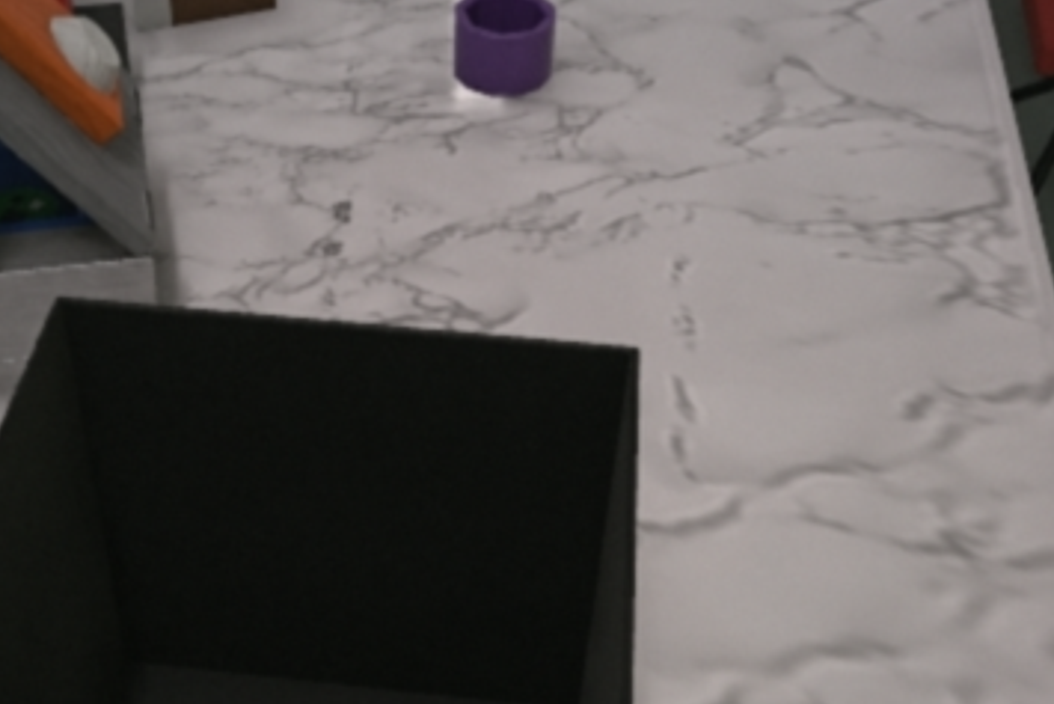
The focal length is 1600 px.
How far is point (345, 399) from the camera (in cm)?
39.5
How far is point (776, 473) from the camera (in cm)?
54.5
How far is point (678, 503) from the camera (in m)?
0.54
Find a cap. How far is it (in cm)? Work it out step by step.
Position in the image: (506, 22)
Opposite edges: (455, 41), (555, 41)
Apparent size = 555 - 455 = 100 px
True size ≈ 4.4 cm
Distance = focal length · true size / apparent size = 1600 · 4.4 / 100 = 70.4 cm
